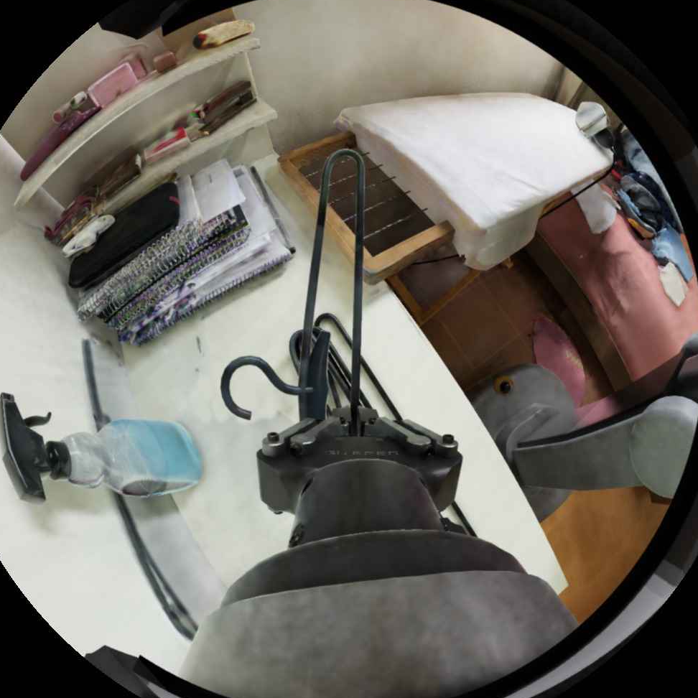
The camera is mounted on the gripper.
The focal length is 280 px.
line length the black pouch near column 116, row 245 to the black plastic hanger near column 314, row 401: 0.330m
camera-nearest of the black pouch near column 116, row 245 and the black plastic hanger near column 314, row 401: the black plastic hanger
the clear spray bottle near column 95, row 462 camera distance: 0.153m
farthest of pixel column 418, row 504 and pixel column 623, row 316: pixel column 623, row 316
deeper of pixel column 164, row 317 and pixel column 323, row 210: pixel column 164, row 317
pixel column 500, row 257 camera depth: 0.387m
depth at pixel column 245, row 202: 0.378m
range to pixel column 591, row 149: 0.400m
